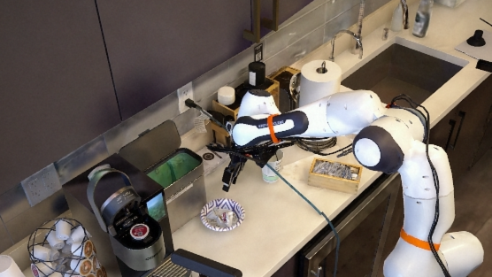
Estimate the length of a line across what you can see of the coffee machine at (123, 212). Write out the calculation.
Actual size ≈ 31.7 cm
Endpoints: (95, 165), (155, 266)
Size in the image = √((155 - 95)² + (266 - 165)²) = 117 px
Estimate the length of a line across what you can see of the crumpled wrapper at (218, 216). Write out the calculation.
Actual size ≈ 8.4 cm
Endpoints: (208, 213), (231, 220)
Size in the image = √((231 - 208)² + (220 - 213)²) = 24 px
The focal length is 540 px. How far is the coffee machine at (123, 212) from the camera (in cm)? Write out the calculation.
Distance = focal length · actual size / size in the image = 540 · 31.7 / 117 = 146.3 cm
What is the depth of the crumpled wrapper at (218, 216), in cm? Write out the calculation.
Distance = focal length · actual size / size in the image = 540 · 8.4 / 24 = 189.0 cm
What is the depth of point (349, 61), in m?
2.53
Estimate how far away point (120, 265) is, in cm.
155.9
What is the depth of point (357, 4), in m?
2.53
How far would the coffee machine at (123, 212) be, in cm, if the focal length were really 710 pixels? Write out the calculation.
Distance = focal length · actual size / size in the image = 710 · 31.7 / 117 = 192.4 cm
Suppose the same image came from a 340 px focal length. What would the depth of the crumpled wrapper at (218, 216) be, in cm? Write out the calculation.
Distance = focal length · actual size / size in the image = 340 · 8.4 / 24 = 119.0 cm
